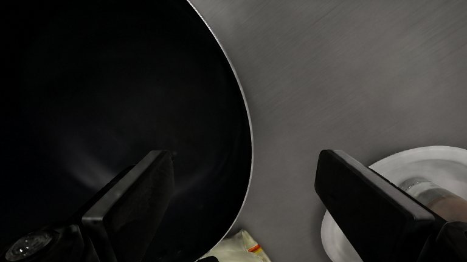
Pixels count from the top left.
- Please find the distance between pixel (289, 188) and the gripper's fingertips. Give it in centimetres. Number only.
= 18.6
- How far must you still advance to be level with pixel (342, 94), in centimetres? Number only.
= 12.9
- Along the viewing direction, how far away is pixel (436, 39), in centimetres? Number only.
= 17.8
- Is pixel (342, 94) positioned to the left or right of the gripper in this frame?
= right
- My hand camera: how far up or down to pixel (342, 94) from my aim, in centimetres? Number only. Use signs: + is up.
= 1.4
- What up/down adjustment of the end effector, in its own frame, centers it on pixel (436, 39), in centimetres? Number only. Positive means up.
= 7.2
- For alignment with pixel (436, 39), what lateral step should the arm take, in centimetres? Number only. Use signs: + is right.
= 20.9
